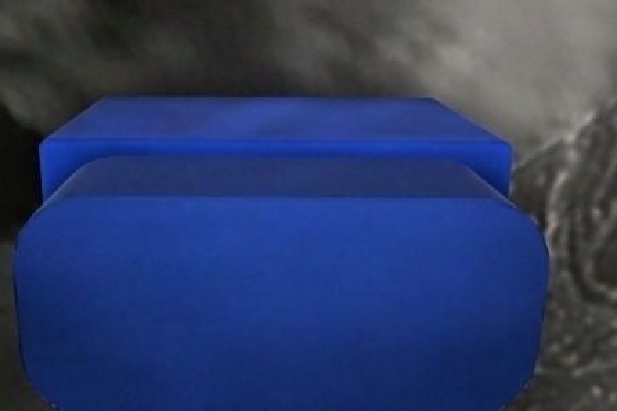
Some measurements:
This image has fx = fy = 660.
Q1. Are my finger tips less than 0.9 inches off from the spot at [281, 83]? True or false?
A1. False.

Q2. remaining fingertip advance to the spot at [584, 230]? [inches]
A2. About 1.5 inches.

Q3. Left/right offset of the spot at [584, 230] with respect to the end effector? [inches]
A3. 2.4 inches to the right.

